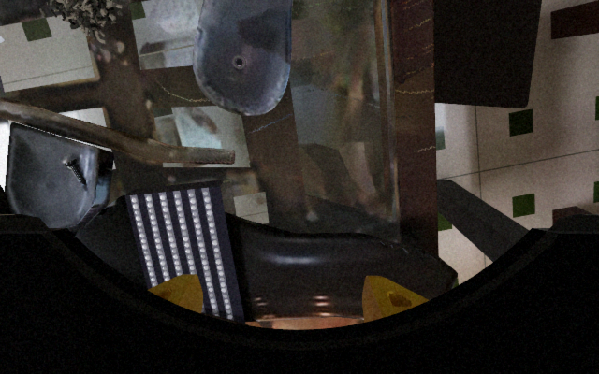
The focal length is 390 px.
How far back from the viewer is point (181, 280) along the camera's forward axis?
10.7 centimetres

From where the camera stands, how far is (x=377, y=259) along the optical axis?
232mm

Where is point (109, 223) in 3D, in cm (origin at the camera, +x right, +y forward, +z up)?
(-11.9, 24.2, -2.3)

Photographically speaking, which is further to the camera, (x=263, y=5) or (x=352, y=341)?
(x=263, y=5)

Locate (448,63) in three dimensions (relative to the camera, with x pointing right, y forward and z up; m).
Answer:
(0.162, 0.419, 0.135)

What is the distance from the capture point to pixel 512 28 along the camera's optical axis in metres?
0.411

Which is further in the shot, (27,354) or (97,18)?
(97,18)

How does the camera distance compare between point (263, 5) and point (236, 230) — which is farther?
point (236, 230)

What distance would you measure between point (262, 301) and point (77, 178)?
0.135 meters

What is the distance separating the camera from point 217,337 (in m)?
0.017

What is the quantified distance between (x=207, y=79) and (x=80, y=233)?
12.6cm

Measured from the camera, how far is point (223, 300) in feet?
0.804

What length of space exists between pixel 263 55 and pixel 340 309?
0.524ft

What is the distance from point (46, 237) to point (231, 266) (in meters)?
0.230

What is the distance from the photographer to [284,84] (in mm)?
219

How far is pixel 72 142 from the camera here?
21.8 cm

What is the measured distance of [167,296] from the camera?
0.104m
